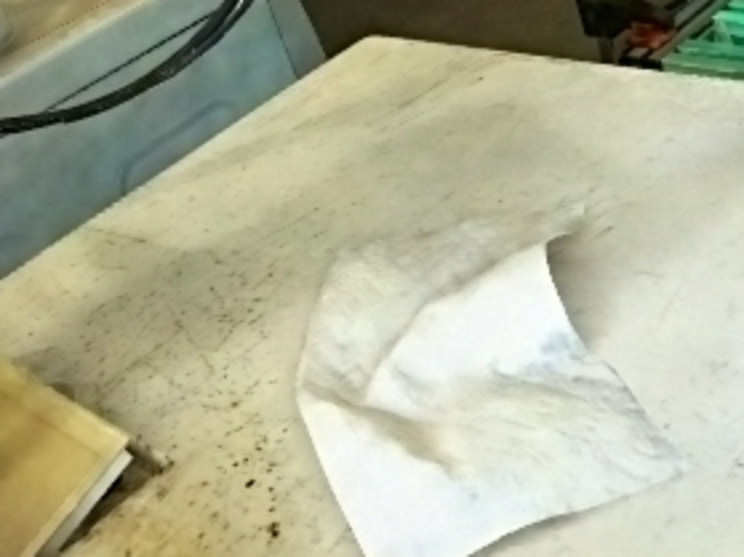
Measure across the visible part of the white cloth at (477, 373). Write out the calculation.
True span ≈ 13.2 cm
Endpoints: (312, 439), (575, 335)
Span in pixels = √((575 − 312)² + (439 − 335)²) = 283 px
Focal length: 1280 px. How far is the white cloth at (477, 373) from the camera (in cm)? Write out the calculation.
Depth = focal length × true span / span in pixels = 1280 × 13.2 / 283 = 59.7 cm
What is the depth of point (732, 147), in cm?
72.0
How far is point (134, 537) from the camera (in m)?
0.59
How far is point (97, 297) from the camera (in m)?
0.79
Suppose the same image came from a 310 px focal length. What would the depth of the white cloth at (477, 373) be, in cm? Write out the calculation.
Depth = focal length × true span / span in pixels = 310 × 13.2 / 283 = 14.5 cm
